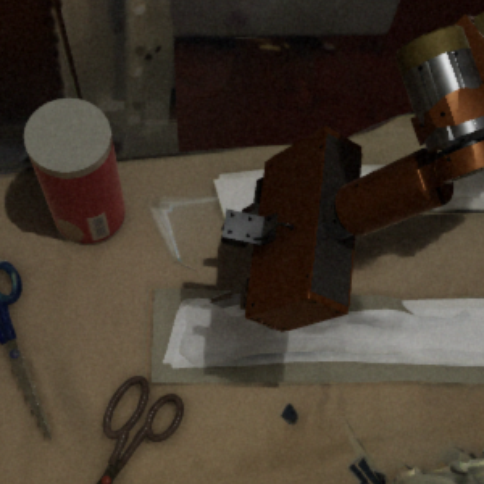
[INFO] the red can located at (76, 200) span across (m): 0.08
